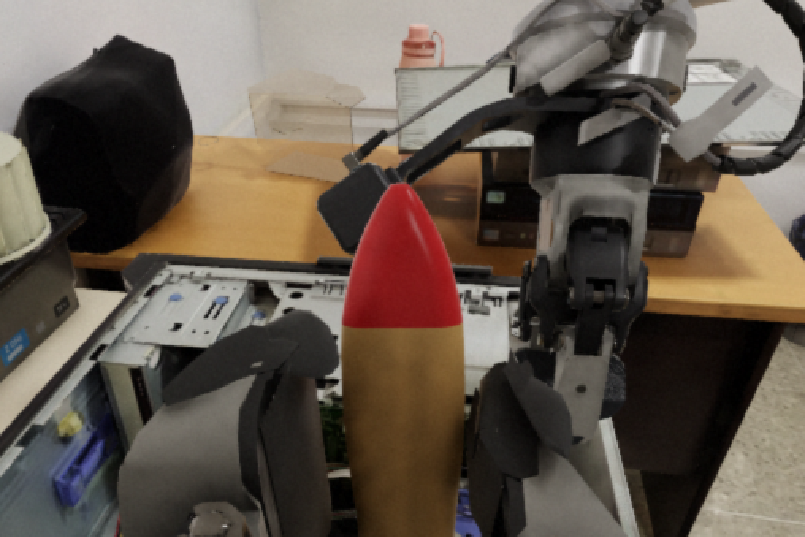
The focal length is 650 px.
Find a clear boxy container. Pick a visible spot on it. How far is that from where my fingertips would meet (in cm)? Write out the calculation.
Where the fingertips would meet: pixel (402, 391), depth: about 13.5 cm
Clear boxy container: pixel (290, 111), depth: about 124.2 cm
Ahead = object depth - fingertip depth = 124.2 - 13.5 = 110.7 cm
Right of the fingertips: about -15.2 cm
Down from the fingertips: about -47.2 cm
Straight-line distance = sqrt(ahead^2 + right^2 + down^2) = sqrt(110.7^2 + (-15.2)^2 + (-47.2)^2) = 121.3 cm
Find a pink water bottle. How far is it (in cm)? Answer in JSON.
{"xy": [412, 53], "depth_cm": 122.3}
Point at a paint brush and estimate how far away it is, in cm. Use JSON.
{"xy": [395, 431], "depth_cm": 12.3}
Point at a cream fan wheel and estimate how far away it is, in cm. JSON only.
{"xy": [0, 178], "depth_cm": 71.7}
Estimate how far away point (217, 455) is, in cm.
8.7
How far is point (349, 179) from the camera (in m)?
0.276
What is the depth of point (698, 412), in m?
1.145
